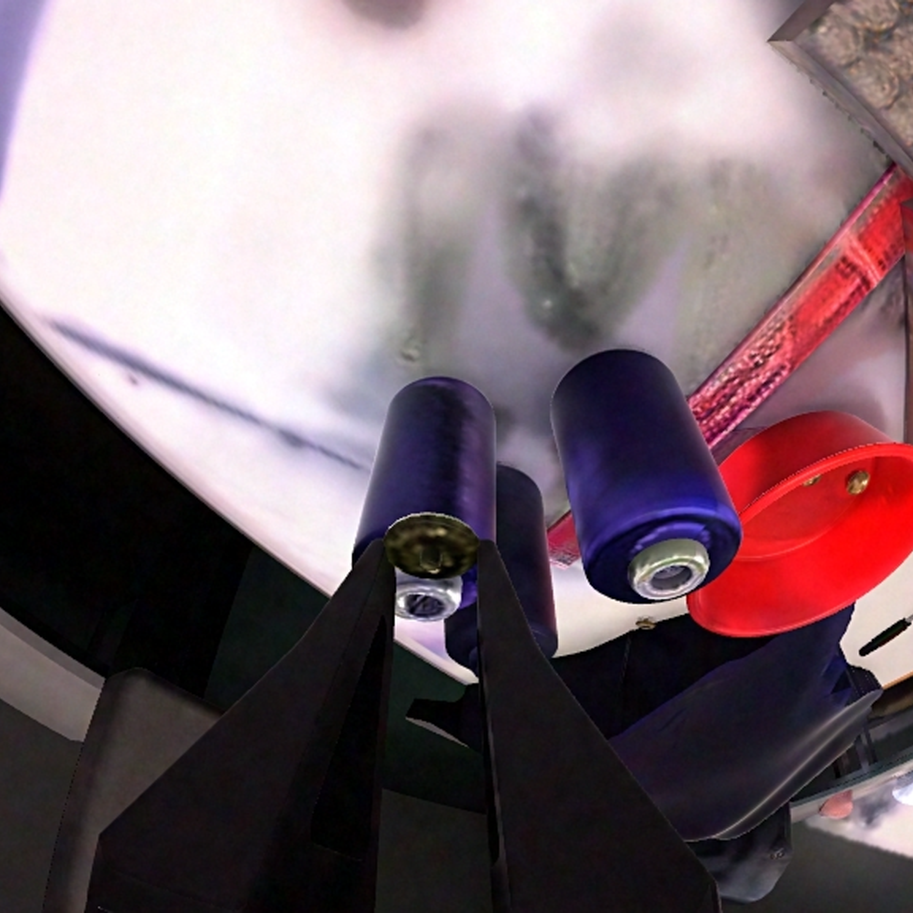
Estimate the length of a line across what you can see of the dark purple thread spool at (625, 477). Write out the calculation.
True size ≈ 5.2 cm
Endpoints: (567, 492), (713, 456)
Size in pixels = √((713 - 567)² + (492 - 456)²) = 150 px
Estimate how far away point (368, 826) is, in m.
0.07
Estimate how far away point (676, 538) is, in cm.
14.1
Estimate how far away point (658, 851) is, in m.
0.04
